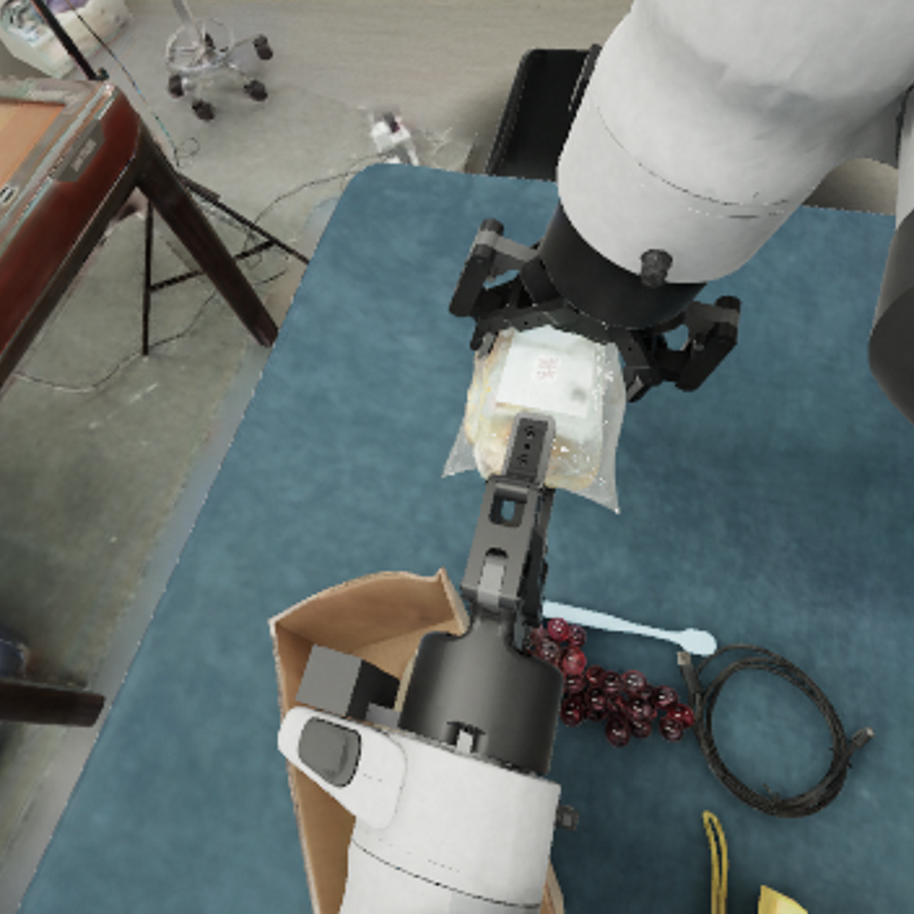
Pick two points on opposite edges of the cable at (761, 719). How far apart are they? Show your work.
Physical span: about 11.2 cm
Edges: (715, 776), (801, 671)
Span in pixels = sqrt((801 - 715)^2 + (776 - 671)^2) = 136 px
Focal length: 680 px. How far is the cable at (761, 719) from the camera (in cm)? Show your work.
Depth = focal length * physical span / span in pixels = 680 * 11.2 / 136 = 56.0 cm
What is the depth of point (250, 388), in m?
1.714
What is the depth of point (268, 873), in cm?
55.3
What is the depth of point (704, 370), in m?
0.354
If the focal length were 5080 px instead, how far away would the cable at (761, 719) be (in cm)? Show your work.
Depth = focal length * physical span / span in pixels = 5080 * 11.2 / 136 = 418.4 cm
